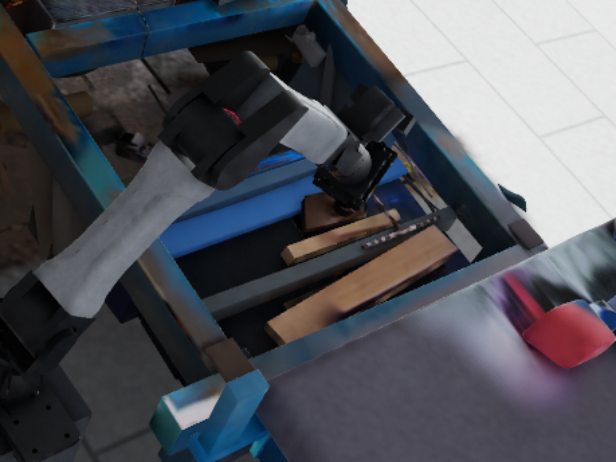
What is the direct line distance between the spot at pixel [499, 360] and the narrow wooden strip at [298, 255] in meters?

0.40 m

Work out how far the spot at pixel [499, 360] is from the camera's viewpoint. In meters, please.

1.34 m

Estimate the distance that separates the spot at pixel [184, 247] and the spot at pixel [294, 286]. In meters, please.

0.17 m

Range to the narrow wooden strip at [298, 255] in meters?

1.63 m

depth check: the spot at pixel [294, 286] vs the spot at pixel [70, 306], which is farther

The spot at pixel [294, 286]

Find the real distance, not the image one, between the spot at pixel [493, 458] and the spot at pixel [70, 306]. In meters, please.

0.51 m

Tell me the distance between the spot at pixel [317, 325] and the spot at pixel [377, 220]. In meters, please.

0.26 m

depth check: the spot at pixel [493, 458] vs the spot at pixel [184, 247], which is farther

The spot at pixel [184, 247]

